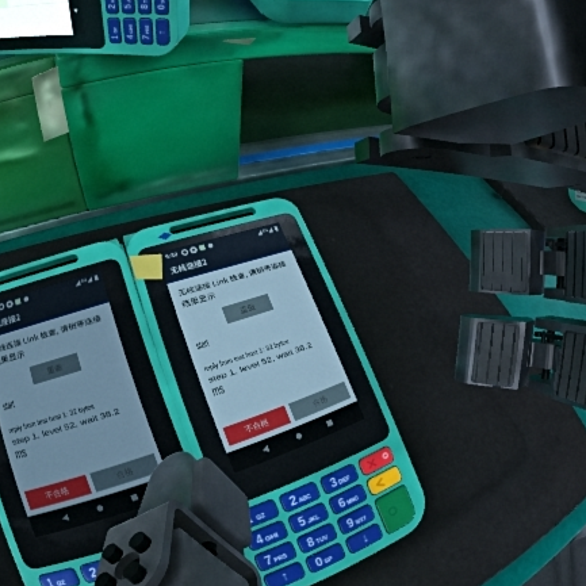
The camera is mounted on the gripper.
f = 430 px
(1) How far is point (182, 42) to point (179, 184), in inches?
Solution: 3.9 inches
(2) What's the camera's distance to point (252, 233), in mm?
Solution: 176 millimetres
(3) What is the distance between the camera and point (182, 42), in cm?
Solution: 20.3 centimetres
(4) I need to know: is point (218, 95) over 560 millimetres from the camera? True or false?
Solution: false
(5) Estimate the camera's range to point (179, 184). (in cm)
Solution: 27.5 centimetres
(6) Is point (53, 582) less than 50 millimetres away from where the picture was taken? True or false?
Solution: false
